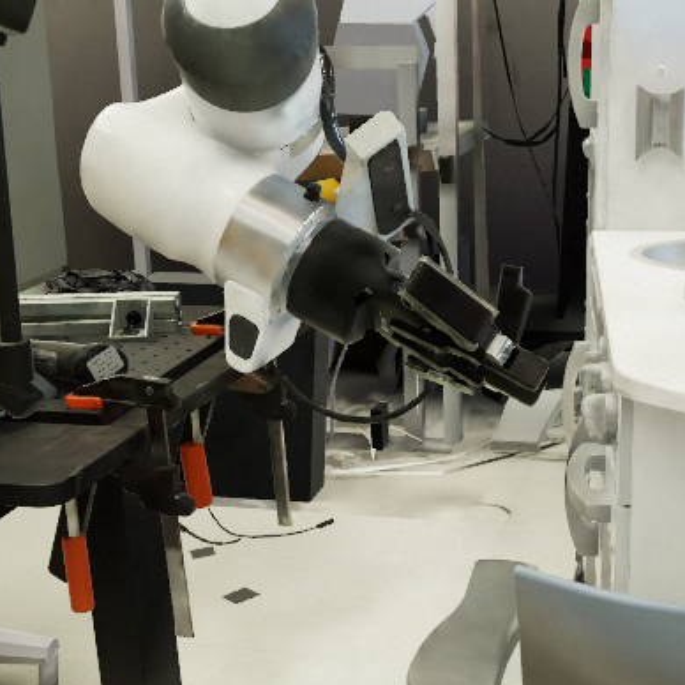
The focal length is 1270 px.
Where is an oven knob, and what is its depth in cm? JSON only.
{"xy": [604, 433], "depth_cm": 80.8}
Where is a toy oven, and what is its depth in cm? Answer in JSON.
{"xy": [588, 459], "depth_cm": 93.7}
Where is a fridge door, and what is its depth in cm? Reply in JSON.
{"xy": [594, 11], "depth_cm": 120.7}
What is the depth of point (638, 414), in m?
0.760
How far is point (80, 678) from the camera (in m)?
2.184
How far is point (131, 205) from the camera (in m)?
0.854
